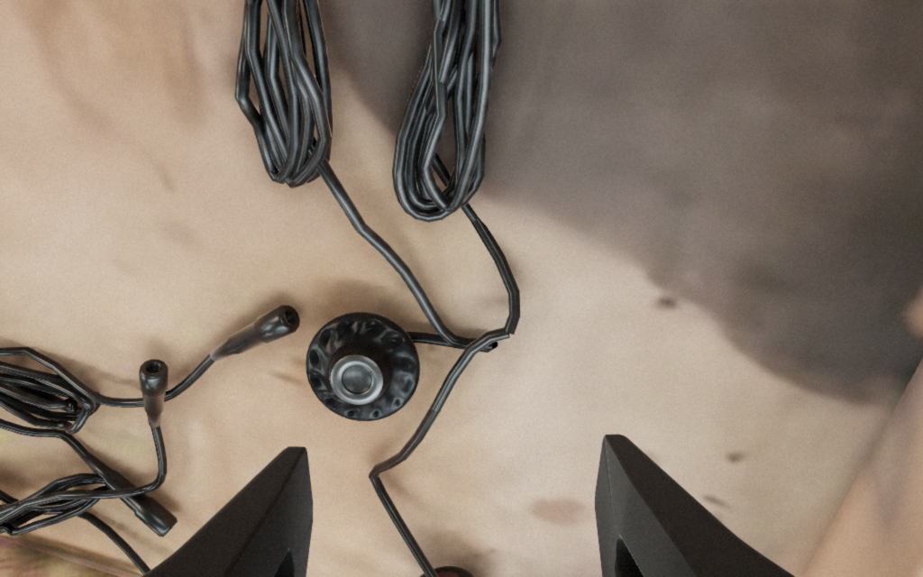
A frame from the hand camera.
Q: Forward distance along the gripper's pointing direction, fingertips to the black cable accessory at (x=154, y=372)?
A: 16.4cm
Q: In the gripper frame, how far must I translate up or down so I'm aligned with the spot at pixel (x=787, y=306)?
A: down: 4.3cm
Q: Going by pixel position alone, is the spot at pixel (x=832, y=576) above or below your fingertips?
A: below
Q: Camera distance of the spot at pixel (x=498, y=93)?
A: 22.8cm
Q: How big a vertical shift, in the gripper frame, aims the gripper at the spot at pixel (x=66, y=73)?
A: up: 1.4cm
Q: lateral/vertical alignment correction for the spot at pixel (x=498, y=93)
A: right: 1.3cm, then up: 1.7cm
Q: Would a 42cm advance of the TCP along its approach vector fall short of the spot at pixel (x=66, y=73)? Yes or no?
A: no
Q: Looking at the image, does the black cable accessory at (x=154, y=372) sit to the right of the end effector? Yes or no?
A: no
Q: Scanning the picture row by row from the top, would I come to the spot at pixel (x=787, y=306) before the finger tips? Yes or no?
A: yes
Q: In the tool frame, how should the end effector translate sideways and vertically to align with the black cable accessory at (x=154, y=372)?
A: left: 12.1cm, then down: 10.2cm
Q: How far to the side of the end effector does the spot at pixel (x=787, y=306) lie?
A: right: 10.3cm
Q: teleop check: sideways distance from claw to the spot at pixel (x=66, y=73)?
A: left: 13.2cm
